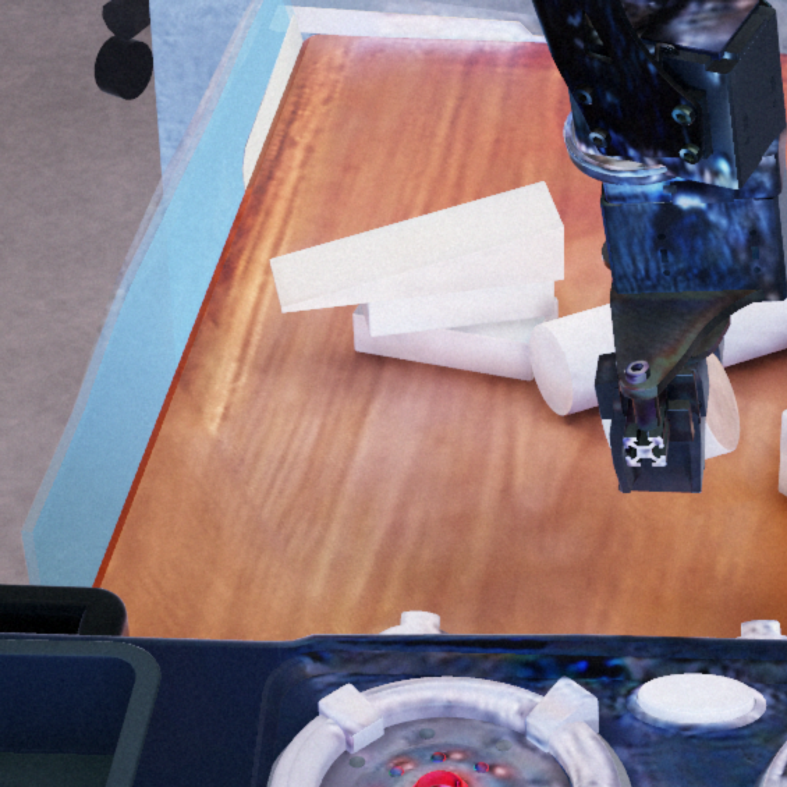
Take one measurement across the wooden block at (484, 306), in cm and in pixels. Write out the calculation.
True span ~ 6.1 cm
Edge pixels: (364, 320), (554, 298)
Apparent span = sqrt((554 - 364)**2 + (320 - 298)**2) = 191 px
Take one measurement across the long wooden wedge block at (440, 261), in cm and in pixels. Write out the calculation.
True span ~ 9.2 cm
Edge pixels: (281, 307), (564, 227)
Apparent span = sqrt((564 - 281)**2 + (307 - 227)**2) = 294 px
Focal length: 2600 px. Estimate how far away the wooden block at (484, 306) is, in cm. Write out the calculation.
Distance from the camera = focal length * true span / apparent span = 2600 * 6.1 / 191 = 83.0 cm
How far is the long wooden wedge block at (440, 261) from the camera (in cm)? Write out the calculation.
Distance from the camera = focal length * true span / apparent span = 2600 * 9.2 / 294 = 81.4 cm
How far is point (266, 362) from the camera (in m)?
0.84
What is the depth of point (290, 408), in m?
0.82
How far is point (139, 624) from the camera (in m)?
0.74
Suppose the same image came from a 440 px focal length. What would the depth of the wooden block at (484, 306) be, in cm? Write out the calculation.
Distance from the camera = focal length * true span / apparent span = 440 * 6.1 / 191 = 14.1 cm
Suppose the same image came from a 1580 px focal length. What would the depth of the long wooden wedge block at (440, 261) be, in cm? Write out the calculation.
Distance from the camera = focal length * true span / apparent span = 1580 * 9.2 / 294 = 49.4 cm
